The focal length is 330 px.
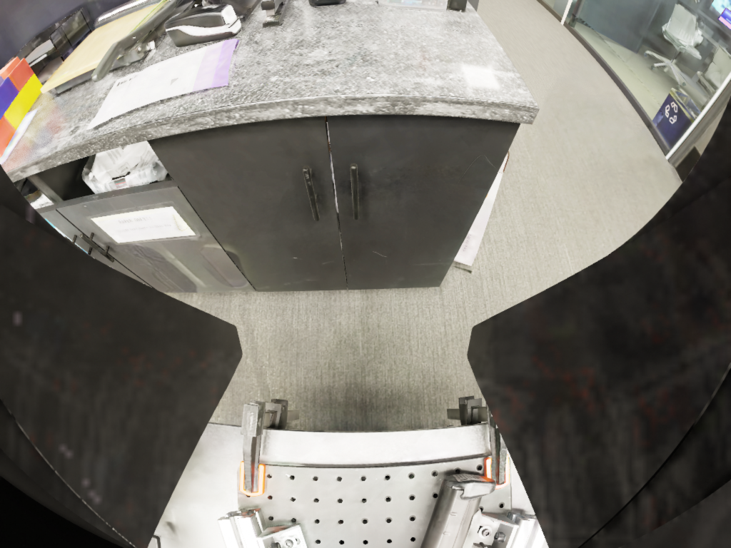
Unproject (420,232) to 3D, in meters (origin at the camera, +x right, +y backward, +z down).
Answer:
(0.131, -0.783, -0.098)

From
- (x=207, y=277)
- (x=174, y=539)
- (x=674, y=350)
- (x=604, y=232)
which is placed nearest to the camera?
(x=674, y=350)

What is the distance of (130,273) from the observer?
3.078 ft

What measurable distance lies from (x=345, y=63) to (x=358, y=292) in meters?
0.864

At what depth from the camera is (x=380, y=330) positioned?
1159 mm

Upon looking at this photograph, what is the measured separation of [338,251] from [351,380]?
47.8cm

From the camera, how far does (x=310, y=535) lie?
0.914 ft

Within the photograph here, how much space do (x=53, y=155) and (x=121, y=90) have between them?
0.601 feet

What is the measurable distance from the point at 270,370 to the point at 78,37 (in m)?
1.300

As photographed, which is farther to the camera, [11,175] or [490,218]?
[490,218]

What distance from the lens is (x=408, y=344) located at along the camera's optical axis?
113.6cm

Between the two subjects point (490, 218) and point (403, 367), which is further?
point (490, 218)

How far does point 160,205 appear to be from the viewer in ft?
2.041

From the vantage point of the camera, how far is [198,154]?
0.502 m

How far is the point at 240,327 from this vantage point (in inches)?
45.64

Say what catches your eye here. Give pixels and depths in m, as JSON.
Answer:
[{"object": "cabinet door", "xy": [143, 237], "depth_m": 0.735}, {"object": "grey cylinder", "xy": [466, 518], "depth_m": 0.254}]

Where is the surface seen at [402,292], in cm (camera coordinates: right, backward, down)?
(13.4, -121.5, 6.7)

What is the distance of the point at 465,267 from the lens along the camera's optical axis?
125.5 cm
